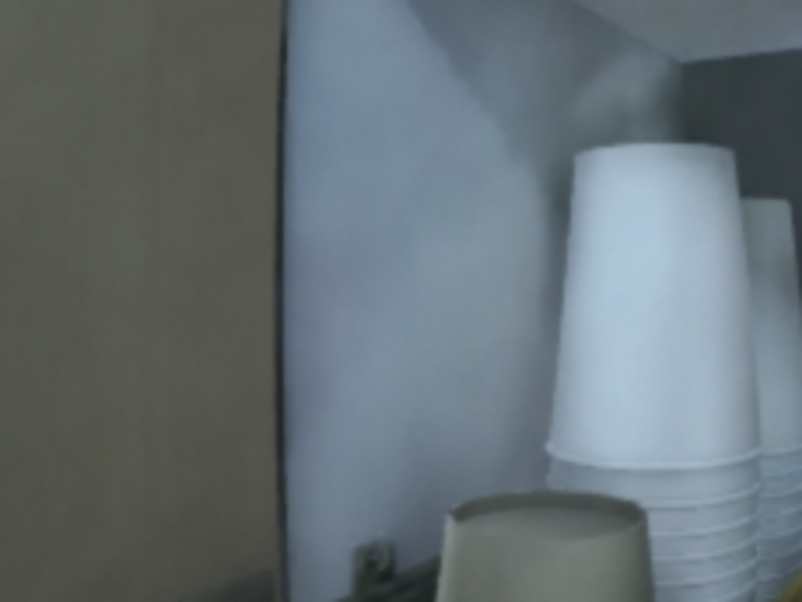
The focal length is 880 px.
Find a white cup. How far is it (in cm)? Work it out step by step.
Pixel: (674, 362)
Edges: (656, 144), (656, 472)
Apparent size = 472 - 144 = 328 px
Real size ~ 10.6 cm
Distance from the camera = focal length * real size / apparent size = 880 * 10.6 / 328 = 28.4 cm
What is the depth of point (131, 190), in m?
0.171
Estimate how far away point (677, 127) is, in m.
0.451
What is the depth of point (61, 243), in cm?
15.7
